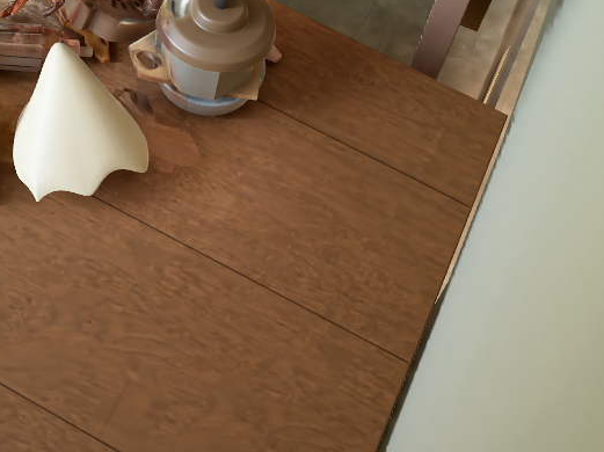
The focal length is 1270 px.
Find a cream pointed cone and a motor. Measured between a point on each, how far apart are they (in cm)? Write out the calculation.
Cream pointed cone: at (66, 138), depth ≈ 112.3 cm
Motor: at (212, 60), depth ≈ 116.5 cm
Gap in the image plane ≈ 14.8 cm
Depth gap = 116.5 − 112.3 = 4.2 cm
Straight-line distance = √(gap in the image plane² + depth gap²) = √(14.8² + 4.2²) = 15.4 cm
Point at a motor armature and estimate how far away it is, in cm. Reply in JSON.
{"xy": [2, 51], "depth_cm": 119.6}
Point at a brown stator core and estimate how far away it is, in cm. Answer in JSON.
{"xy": [126, 15], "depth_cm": 122.9}
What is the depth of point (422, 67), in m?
1.404
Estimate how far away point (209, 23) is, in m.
1.169
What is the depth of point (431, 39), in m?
1.367
